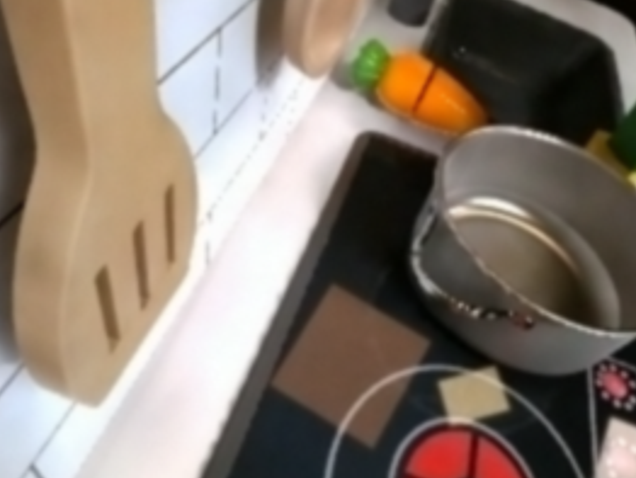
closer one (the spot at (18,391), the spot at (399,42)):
spot at (18,391)
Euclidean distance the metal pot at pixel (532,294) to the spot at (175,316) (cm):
17
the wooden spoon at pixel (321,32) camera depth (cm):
17
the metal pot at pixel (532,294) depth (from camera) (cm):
25
